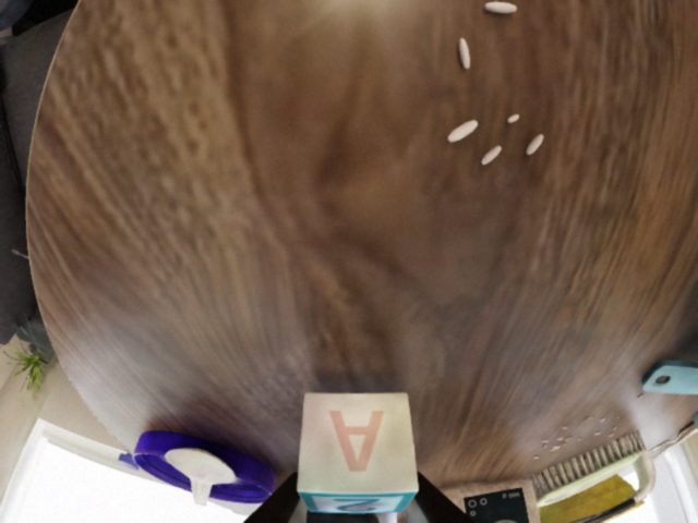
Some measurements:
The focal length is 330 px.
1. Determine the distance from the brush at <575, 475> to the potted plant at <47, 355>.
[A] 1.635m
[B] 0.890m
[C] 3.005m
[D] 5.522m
[A]
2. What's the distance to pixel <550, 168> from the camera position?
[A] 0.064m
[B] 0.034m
[A]
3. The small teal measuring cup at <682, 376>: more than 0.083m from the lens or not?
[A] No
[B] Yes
[B]
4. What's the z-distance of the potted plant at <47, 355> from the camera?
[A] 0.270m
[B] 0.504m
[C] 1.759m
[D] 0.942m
[D]
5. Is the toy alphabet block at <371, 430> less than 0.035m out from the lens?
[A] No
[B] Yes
[A]
